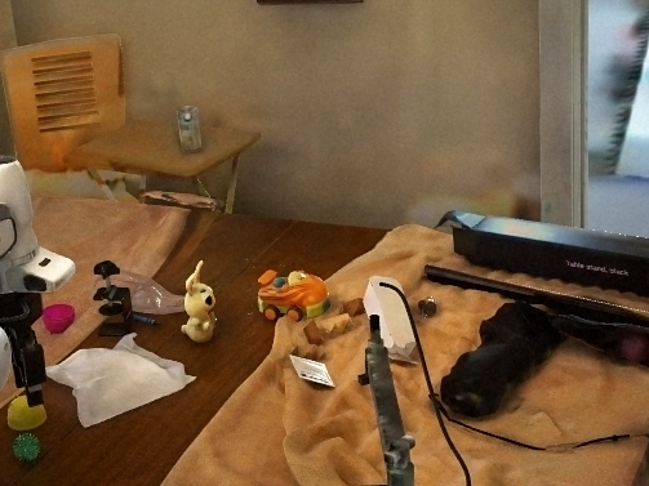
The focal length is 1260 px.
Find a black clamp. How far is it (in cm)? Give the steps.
Location: (116, 328)
Edges: (107, 260), (116, 336)
Size in the image = sqrt((116 - 107)^2 + (336 - 260)^2) = 77 px
True size ≈ 13.3 cm
Distance = focal length * true size / size in the image = 1260 * 13.3 / 77 = 217.6 cm
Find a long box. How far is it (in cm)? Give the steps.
Location: (558, 249)
Edges: (567, 280), (576, 228)
Size in the image = sqrt((576 - 567)^2 + (280 - 228)^2) = 53 px
True size ≈ 9.2 cm
Distance = focal length * true size / size in the image = 1260 * 9.2 / 53 = 218.7 cm
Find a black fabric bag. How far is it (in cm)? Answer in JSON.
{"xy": [488, 379], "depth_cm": 179.9}
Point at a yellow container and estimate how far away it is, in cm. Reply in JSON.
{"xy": [38, 415], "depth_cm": 189.0}
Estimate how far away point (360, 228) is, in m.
2.485
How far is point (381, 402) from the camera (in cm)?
124.5
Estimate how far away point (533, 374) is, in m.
1.885
